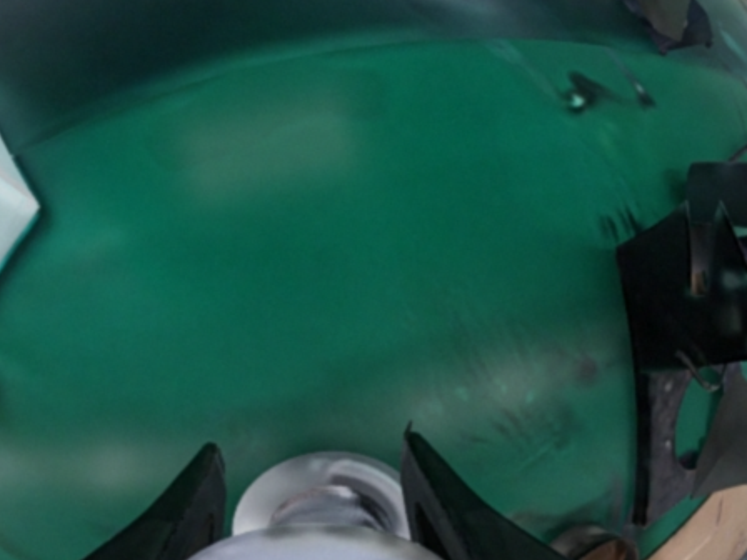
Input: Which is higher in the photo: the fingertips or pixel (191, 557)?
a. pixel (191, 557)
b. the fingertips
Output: b
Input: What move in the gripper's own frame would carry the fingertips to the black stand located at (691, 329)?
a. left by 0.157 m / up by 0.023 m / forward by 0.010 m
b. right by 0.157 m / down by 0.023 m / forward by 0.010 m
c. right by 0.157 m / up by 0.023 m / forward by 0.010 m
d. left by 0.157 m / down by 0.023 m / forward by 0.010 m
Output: c
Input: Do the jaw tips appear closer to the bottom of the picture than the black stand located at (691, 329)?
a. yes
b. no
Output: a
